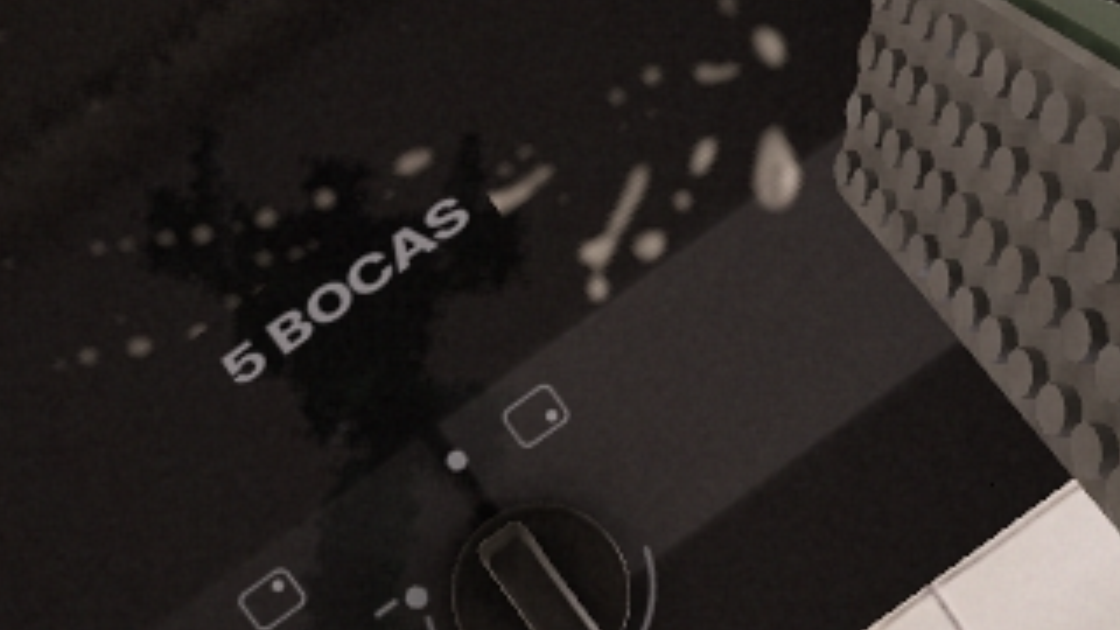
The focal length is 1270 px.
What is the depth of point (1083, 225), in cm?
7.3
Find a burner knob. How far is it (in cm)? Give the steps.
Location: (558, 621)
Endpoints: (451, 574), (629, 612)
Apparent size = √((629 − 451)² + (612 − 574)²) = 182 px
Real size ≈ 4.0 cm
Depth = focal length × real size ÷ apparent size = 1270 × 4.0 ÷ 182 = 27.9 cm
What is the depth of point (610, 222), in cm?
28.5
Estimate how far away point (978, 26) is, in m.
0.088
